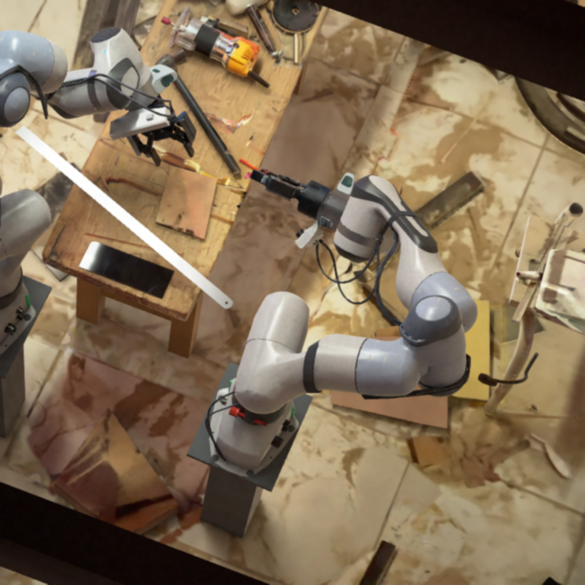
Give me the direct distance from the wooden board at [183, 213] to the spot at [84, 214]. Reply in plain English.
Roughly 21 cm.
Give me the depth of the grey-brown bar at [433, 212]. Reply in plain English.
Its depth is about 522 cm.
How much distance lies between the mallet at [264, 36] and the grey-brown bar at [433, 212], point to point? Reply in plain English.
The distance is about 76 cm.
For the log: distance between the yellow trim router at [216, 46] and the long metal ruler at [209, 292]? Reply in plain English.
approx 58 cm
How far is the spot at [488, 379] to the spot at [132, 130]? Reply in plain English.
Close to 112 cm.
